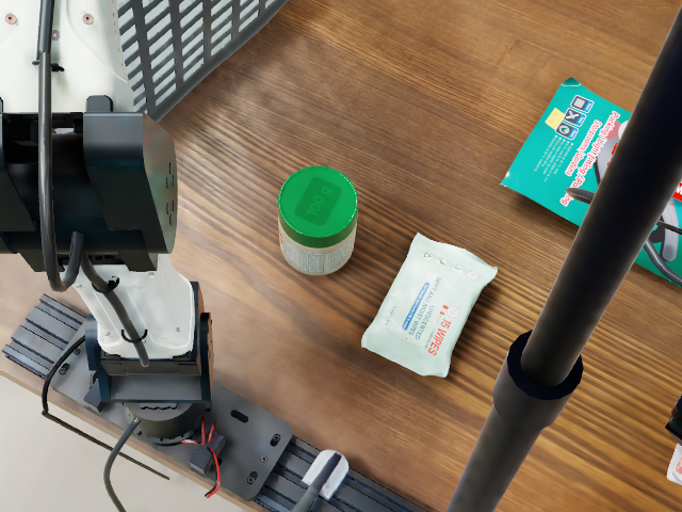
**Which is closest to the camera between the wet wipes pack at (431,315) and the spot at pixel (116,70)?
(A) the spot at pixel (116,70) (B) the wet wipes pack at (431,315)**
(A) the spot at pixel (116,70)

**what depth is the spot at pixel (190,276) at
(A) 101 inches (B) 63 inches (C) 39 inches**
(C) 39 inches

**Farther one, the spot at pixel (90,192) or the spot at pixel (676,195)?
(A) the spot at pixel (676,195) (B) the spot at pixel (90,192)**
(A) the spot at pixel (676,195)

